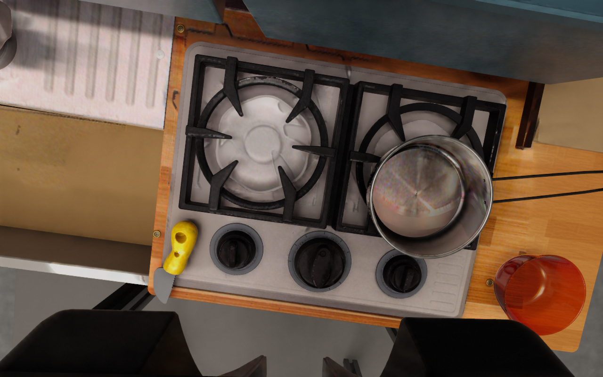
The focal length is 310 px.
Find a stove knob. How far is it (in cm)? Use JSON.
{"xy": [325, 263], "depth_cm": 28.5}
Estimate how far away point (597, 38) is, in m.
0.146
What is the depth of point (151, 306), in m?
0.858
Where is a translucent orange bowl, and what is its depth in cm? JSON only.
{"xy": [554, 288], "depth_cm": 30.9}
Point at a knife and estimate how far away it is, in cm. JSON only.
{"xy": [162, 280], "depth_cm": 29.4}
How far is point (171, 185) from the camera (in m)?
0.295
